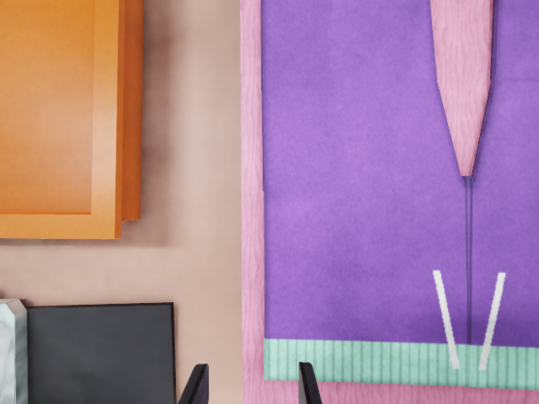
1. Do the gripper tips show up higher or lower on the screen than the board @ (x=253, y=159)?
Lower
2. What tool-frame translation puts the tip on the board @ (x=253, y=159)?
Left 0.5 cm, up 12.1 cm, forward 6.4 cm
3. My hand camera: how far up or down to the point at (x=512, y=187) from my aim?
Up 9.8 cm
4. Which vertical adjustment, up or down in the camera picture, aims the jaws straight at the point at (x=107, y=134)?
Up
